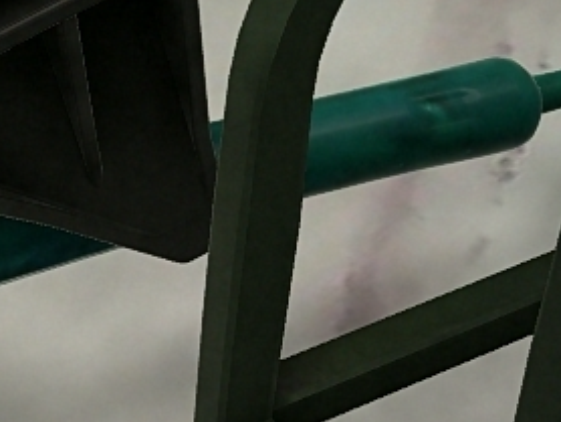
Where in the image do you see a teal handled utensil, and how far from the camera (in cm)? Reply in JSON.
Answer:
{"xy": [438, 108], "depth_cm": 46.1}

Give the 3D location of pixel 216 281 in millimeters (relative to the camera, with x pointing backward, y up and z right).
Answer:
(-360, -11, -10)

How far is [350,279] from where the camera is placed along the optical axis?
20.91 inches

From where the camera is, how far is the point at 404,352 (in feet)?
1.311

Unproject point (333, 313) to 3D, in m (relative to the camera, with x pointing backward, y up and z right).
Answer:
(-0.523, -0.024, 0.013)

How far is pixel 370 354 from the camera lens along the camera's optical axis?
398mm

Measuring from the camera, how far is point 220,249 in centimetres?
35.4

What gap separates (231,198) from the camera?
1.132 ft

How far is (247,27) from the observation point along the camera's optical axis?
326 millimetres

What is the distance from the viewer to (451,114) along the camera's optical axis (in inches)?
18.18

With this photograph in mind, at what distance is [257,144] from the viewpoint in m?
0.333
